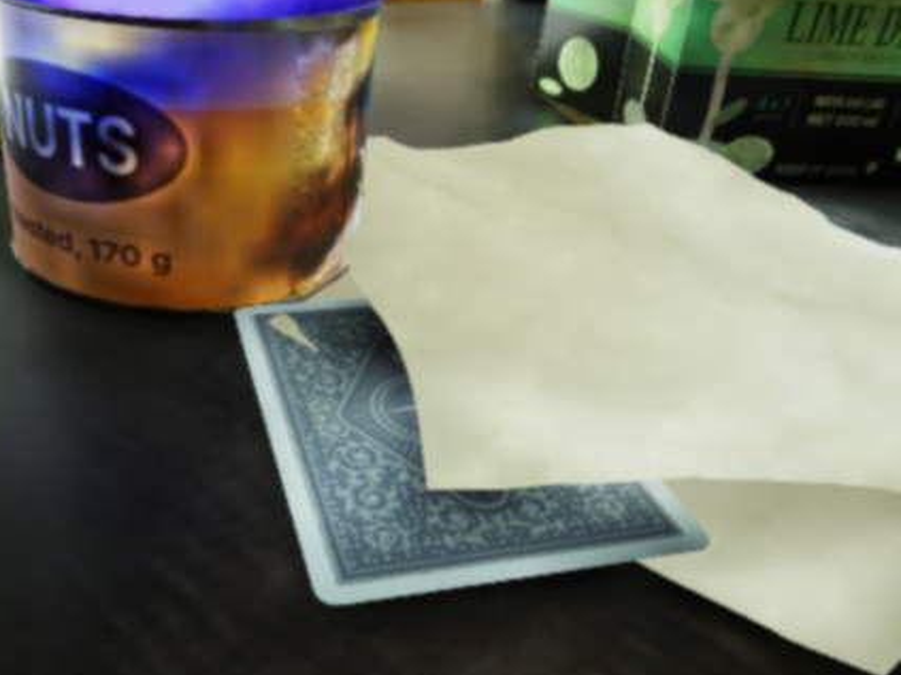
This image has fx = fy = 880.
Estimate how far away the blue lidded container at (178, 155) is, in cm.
18.9
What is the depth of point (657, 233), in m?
0.235
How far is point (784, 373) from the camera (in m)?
0.174
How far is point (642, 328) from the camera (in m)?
0.182
